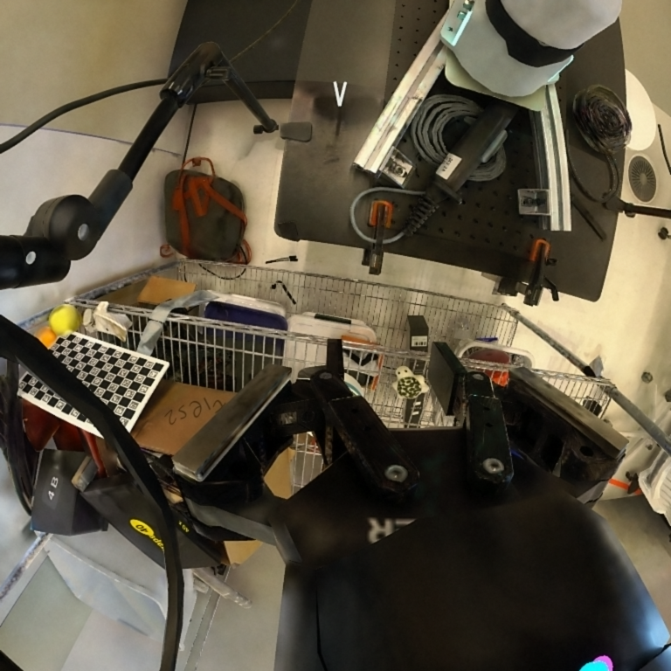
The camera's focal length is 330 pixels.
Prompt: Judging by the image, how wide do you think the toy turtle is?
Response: Something like 5.6 centimetres.

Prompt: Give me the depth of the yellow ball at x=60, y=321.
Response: It's 52.9 centimetres away.

